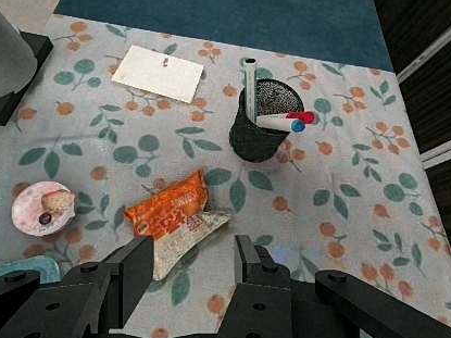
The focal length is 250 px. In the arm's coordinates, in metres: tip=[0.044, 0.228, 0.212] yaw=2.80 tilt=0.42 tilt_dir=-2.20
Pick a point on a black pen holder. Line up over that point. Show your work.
Black pen holder: at (265, 145)
Going straight down, the gripper lands at: (187, 265)
Offset right in the image ≈ 0.098 m
Offset up in the image ≈ 0.153 m
Image right, in the arm's axes = (cos(yaw), sin(yaw)) = (cos(2.80), sin(2.80)) = (-0.942, 0.335)
Image up, in the arm's axes = (-sin(yaw), cos(yaw)) = (-0.335, -0.942)
Move = offset right · image right + offset up · image up = 0.098 · (-0.942, 0.335) + 0.153 · (-0.335, -0.942) = (-0.144, -0.111) m
New position = tip + move = (0.044, 0.228) + (-0.144, -0.111) = (-0.100, 0.117) m
Distance to move = √((-0.144)² + (-0.111)²) = 0.182 m
Already lined up (within 0.02 m)? 0.182 ≥ 0.02, so no
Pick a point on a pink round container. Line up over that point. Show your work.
Pink round container: at (55, 199)
Going straight down, the gripper lands at: (187, 265)
Offset right in the image ≈ -0.161 m
Offset up in the image ≈ 0.072 m
Image right, in the arm's axes = (cos(yaw), sin(yaw)) = (cos(2.80), sin(2.80)) = (-0.942, 0.335)
Image up, in the arm's axes = (-sin(yaw), cos(yaw)) = (-0.335, -0.942)
Move = offset right · image right + offset up · image up = -0.161 · (-0.942, 0.335) + 0.072 · (-0.335, -0.942) = (0.128, -0.122) m
New position = tip + move = (0.044, 0.228) + (0.128, -0.122) = (0.172, 0.106) m
Distance to move = √(0.128² + (-0.122)²) = 0.177 m
Already lined up (within 0.02 m)? 0.177 ≥ 0.02, so no
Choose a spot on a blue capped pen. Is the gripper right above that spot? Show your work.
Blue capped pen: at (287, 126)
Going straight down, the gripper lands at: (187, 265)
Offset right in the image ≈ 0.109 m
Offset up in the image ≈ 0.150 m
Image right, in the arm's axes = (cos(yaw), sin(yaw)) = (cos(2.80), sin(2.80)) = (-0.942, 0.335)
Image up, in the arm's axes = (-sin(yaw), cos(yaw)) = (-0.335, -0.942)
Move = offset right · image right + offset up · image up = 0.109 · (-0.942, 0.335) + 0.150 · (-0.335, -0.942) = (-0.153, -0.105) m
New position = tip + move = (0.044, 0.228) + (-0.153, -0.105) = (-0.109, 0.123) m
Distance to move = √((-0.153)² + (-0.105)²) = 0.186 m
Lined up (within 0.02 m)? 0.186 ≥ 0.02, so no
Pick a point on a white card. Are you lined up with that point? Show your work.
White card: at (183, 87)
Going straight down, the gripper lands at: (187, 265)
Offset right in the image ≈ -0.024 m
Offset up in the image ≈ 0.286 m
Image right, in the arm's axes = (cos(yaw), sin(yaw)) = (cos(2.80), sin(2.80)) = (-0.942, 0.335)
Image up, in the arm's axes = (-sin(yaw), cos(yaw)) = (-0.335, -0.942)
Move = offset right · image right + offset up · image up = -0.024 · (-0.942, 0.335) + 0.286 · (-0.335, -0.942) = (-0.073, -0.277) m
New position = tip + move = (0.044, 0.228) + (-0.073, -0.277) = (-0.029, -0.049) m
Distance to move = √((-0.073)² + (-0.277)²) = 0.286 m
Lined up (within 0.02 m)? 0.286 ≥ 0.02, so no
